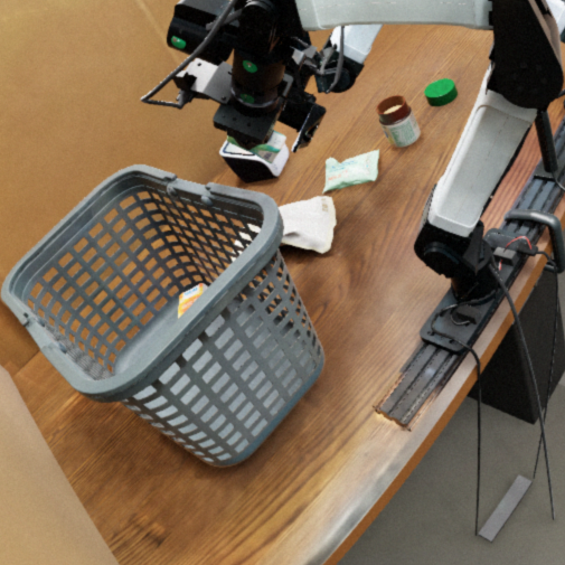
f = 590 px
* **farthest of the spot at (179,450) and the light green wet wipes pack @ (337,180):** The light green wet wipes pack @ (337,180).
* **farthest of the gray plastic basket @ (180,365) and the open cylindrical container @ (393,111):** The open cylindrical container.
* **farthest of the spot at (545,29) and the spot at (254,375):** The spot at (254,375).
* **farthest of the spot at (91,53) and the spot at (71,516):** The spot at (91,53).
